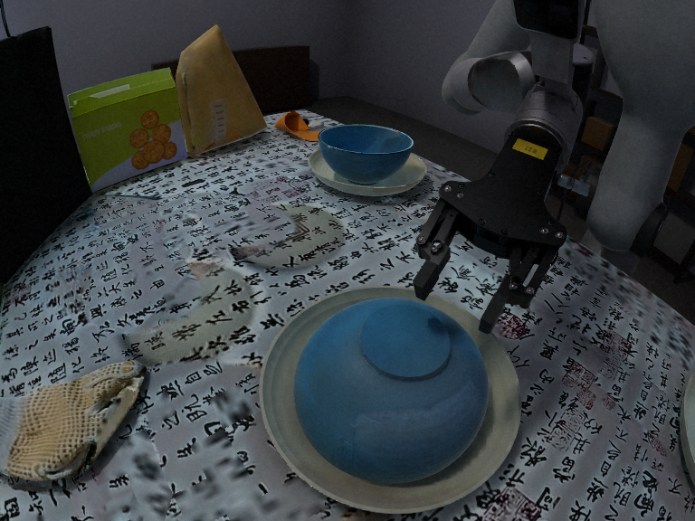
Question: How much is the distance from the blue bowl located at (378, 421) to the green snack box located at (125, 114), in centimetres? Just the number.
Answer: 63.8

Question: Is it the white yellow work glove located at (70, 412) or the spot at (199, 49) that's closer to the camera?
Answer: white yellow work glove located at (70, 412)

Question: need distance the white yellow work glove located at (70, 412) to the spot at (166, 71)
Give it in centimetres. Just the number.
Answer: 60.2

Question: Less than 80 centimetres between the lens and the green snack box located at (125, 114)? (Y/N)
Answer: Y

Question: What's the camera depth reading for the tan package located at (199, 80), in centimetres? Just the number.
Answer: 53.9

